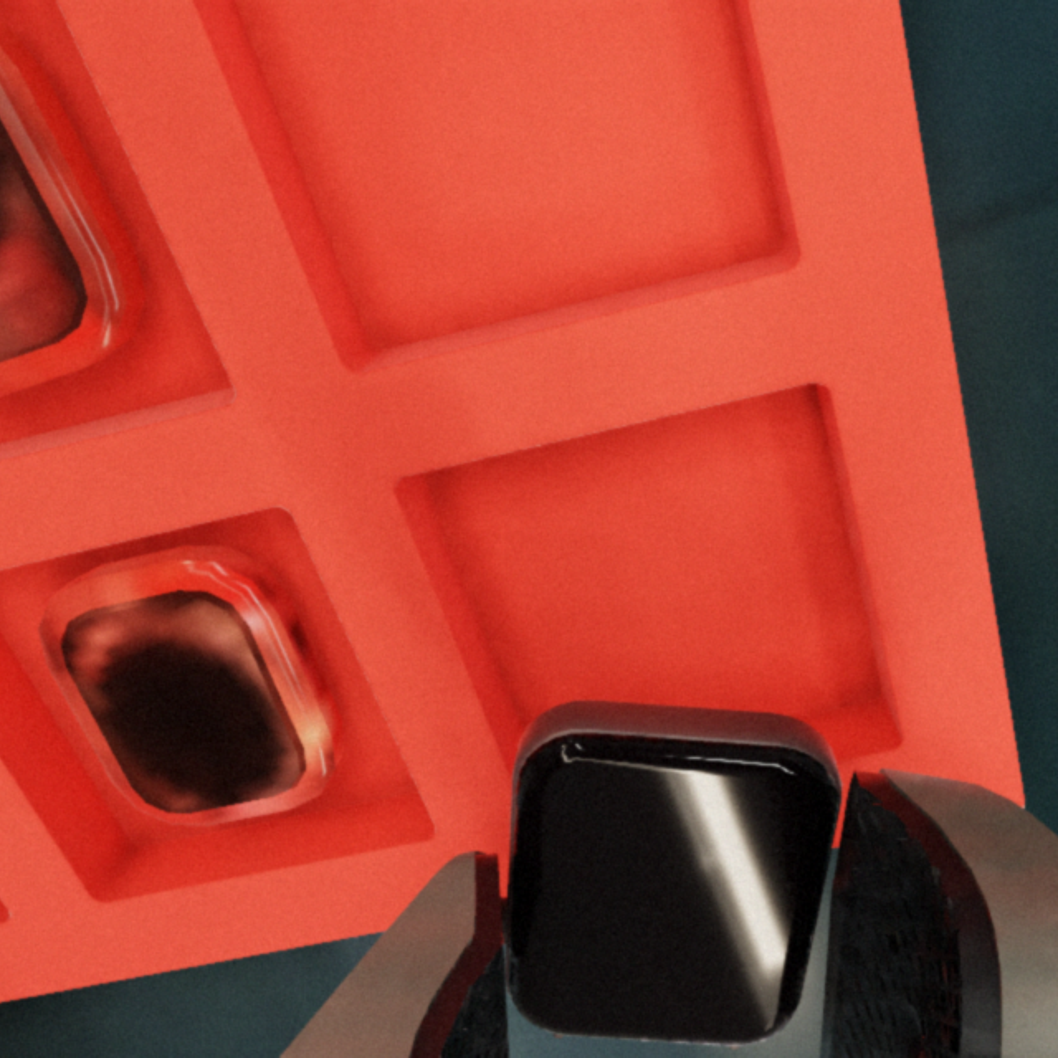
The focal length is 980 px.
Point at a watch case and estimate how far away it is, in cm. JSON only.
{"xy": [174, 650], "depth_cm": 12.6}
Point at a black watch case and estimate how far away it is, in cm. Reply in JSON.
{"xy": [635, 895], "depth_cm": 10.6}
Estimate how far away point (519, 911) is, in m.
0.108
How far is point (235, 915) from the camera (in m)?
0.140
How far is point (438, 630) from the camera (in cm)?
12.2
